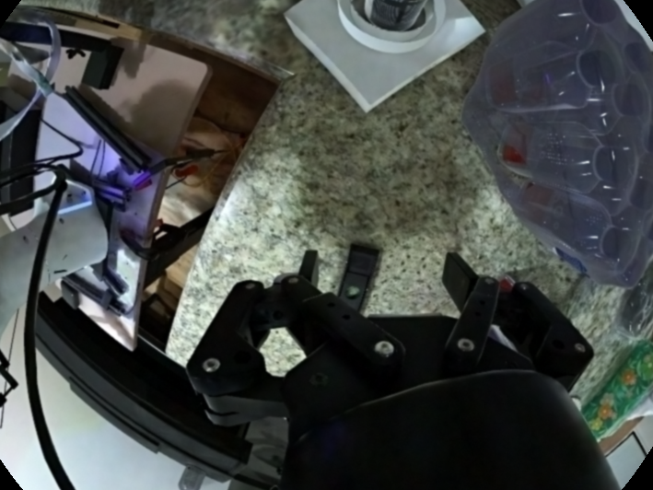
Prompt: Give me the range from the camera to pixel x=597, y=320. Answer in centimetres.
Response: From where the picture was taken, pixel x=597, y=320 is about 23.6 centimetres away.

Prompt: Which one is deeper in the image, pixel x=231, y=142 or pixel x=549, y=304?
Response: For pixel x=549, y=304 versus pixel x=231, y=142, the deeper object is pixel x=231, y=142.

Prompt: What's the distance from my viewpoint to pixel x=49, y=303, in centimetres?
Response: Along the camera's viewing axis, pixel x=49, y=303 is 81.5 centimetres out.

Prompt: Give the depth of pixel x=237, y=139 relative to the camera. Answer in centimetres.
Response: From where the picture was taken, pixel x=237, y=139 is about 111.9 centimetres away.

